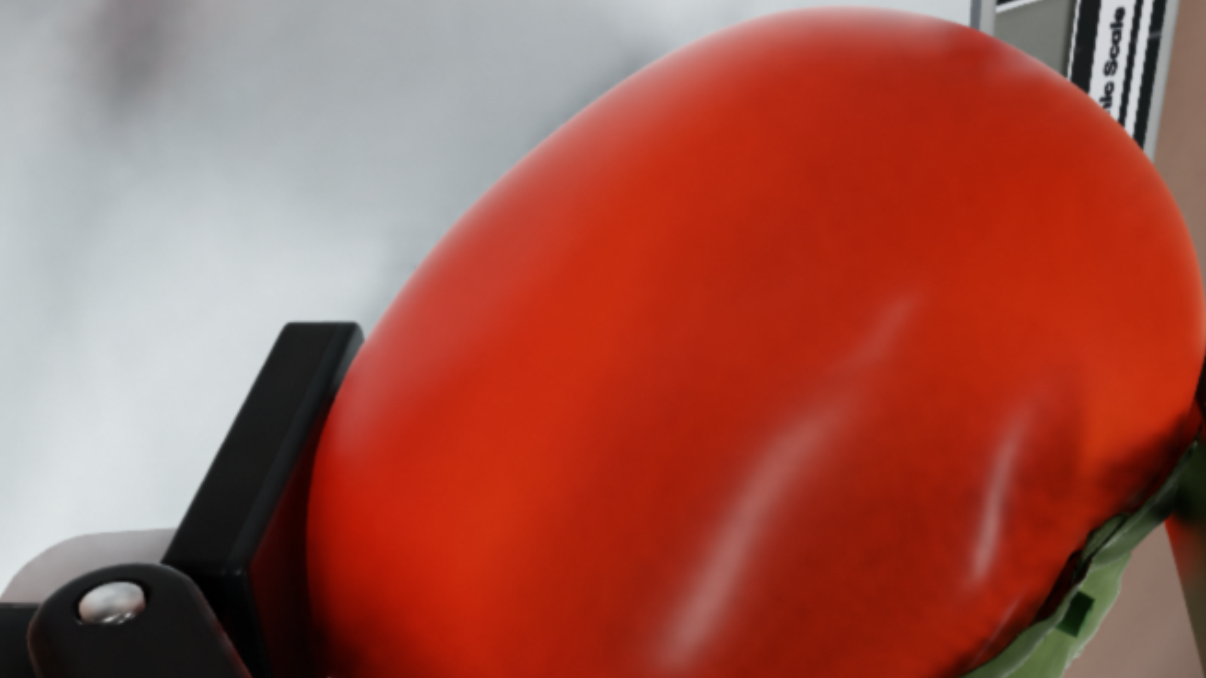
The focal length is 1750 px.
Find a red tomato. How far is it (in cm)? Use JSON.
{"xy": [801, 479], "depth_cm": 12.7}
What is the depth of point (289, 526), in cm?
14.2
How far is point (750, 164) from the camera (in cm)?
13.7
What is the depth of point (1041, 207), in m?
0.137
